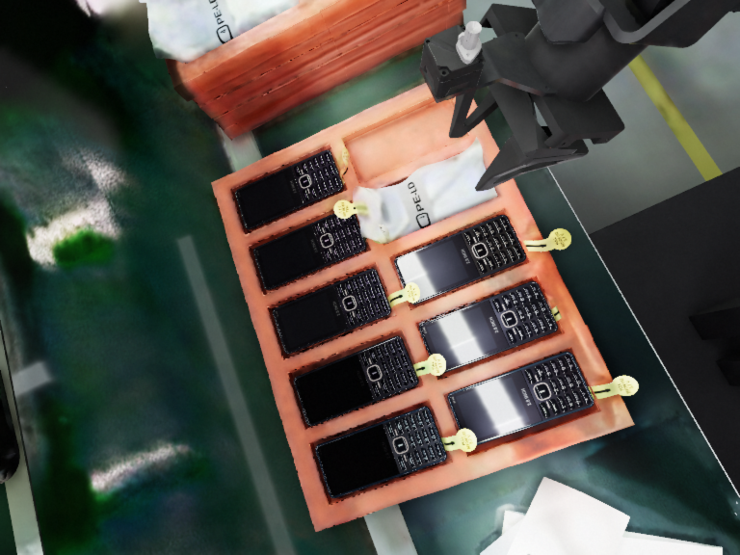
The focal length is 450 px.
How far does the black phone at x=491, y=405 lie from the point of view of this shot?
43.5 centimetres
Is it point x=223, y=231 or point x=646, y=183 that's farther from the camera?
point x=646, y=183
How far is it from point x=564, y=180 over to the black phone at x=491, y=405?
97.0 centimetres
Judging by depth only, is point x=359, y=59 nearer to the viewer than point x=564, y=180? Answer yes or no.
yes
